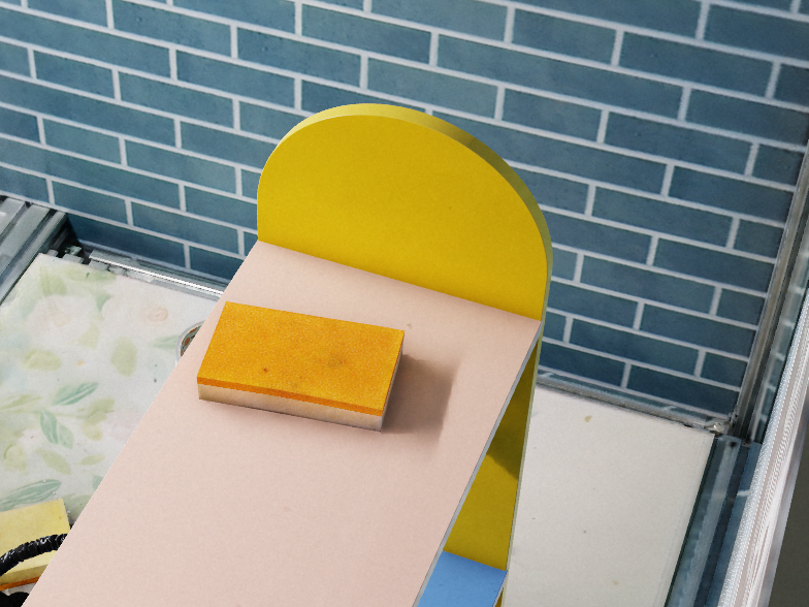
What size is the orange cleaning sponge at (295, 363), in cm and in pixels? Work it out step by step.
Actual size: about 11.7 cm
Endpoints: (208, 347), (393, 381)
Apparent size = sqrt((393 - 208)^2 + (381 - 347)^2) = 188 px
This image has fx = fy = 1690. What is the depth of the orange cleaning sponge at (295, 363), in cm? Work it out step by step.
Distance = focal length * actual size / apparent size = 1690 * 11.7 / 188 = 105.2 cm
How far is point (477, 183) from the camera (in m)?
1.024
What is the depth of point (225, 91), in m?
1.576
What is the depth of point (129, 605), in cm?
93.4
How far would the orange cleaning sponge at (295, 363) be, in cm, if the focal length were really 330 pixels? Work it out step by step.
Distance = focal length * actual size / apparent size = 330 * 11.7 / 188 = 20.5 cm
